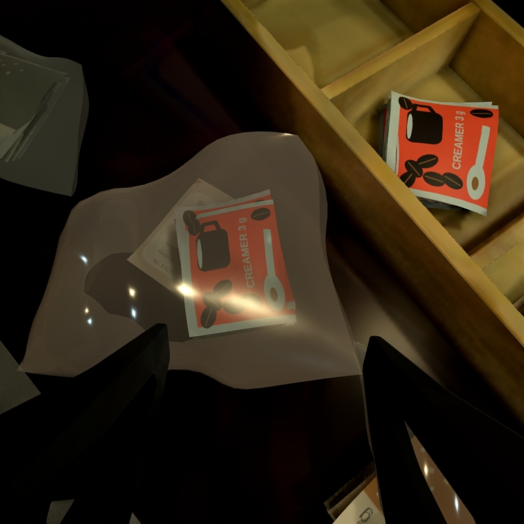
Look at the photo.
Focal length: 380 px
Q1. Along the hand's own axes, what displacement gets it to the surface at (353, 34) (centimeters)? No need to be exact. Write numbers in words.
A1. right five centimetres, then up eight centimetres, then forward twenty centimetres

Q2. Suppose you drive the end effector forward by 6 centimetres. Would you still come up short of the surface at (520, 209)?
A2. yes

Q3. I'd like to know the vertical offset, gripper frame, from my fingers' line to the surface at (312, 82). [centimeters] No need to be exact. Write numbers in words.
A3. up six centimetres

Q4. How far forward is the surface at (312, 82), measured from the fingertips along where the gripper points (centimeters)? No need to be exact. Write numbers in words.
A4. twelve centimetres

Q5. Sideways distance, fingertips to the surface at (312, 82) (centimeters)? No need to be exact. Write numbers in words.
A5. right two centimetres

